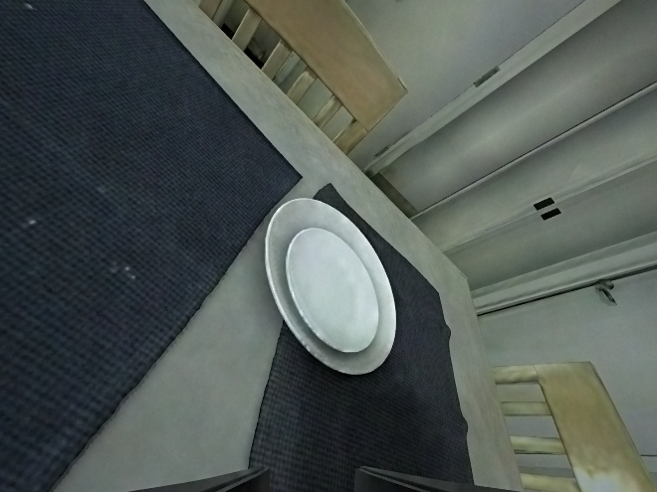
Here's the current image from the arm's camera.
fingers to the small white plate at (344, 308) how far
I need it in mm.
243

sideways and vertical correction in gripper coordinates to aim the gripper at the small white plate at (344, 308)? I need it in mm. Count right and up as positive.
43, -34

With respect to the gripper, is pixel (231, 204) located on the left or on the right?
left

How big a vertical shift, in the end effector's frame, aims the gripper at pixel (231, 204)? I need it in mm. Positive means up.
77

